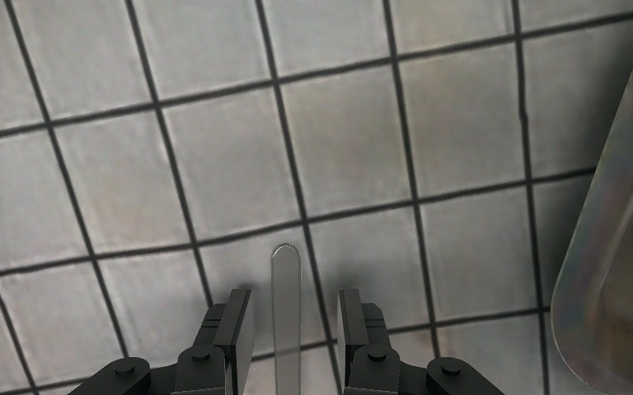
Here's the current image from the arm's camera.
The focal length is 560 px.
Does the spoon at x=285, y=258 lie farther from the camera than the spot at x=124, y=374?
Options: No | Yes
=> Yes
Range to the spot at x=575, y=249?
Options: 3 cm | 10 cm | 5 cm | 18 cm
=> 18 cm
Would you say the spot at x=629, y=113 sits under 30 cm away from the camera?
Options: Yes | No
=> Yes
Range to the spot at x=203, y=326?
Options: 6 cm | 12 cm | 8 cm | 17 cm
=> 17 cm
